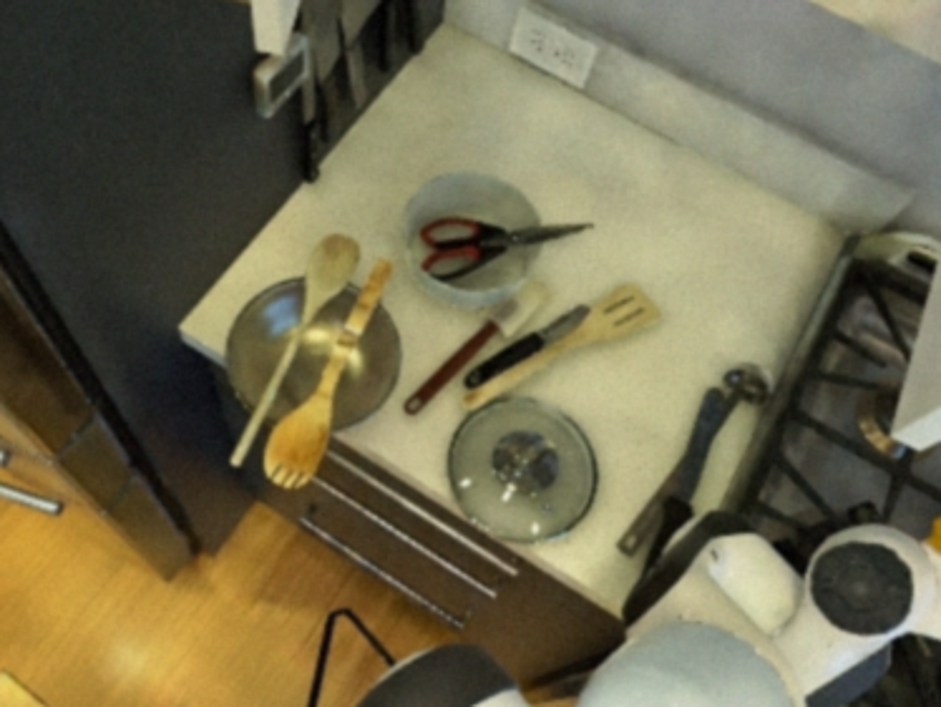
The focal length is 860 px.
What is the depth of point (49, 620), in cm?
174.8
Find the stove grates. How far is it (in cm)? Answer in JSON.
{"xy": [791, 406], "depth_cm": 101.0}
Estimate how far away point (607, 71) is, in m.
1.20
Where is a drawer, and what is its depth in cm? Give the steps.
Pixel: (499, 637)
Opposite edges: (244, 473), (545, 674)
Span in the image = √((545 - 244)² + (674 - 473)²) = 362 px
Physical span ≈ 66.6 cm
Distance = focal length × physical span / span in the image = 860 × 66.6 / 362 = 158.2 cm
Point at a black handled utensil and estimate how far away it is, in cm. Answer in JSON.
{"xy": [688, 481], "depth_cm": 99.8}
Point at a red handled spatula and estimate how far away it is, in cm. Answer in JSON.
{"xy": [512, 318], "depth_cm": 107.4}
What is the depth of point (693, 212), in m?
1.18
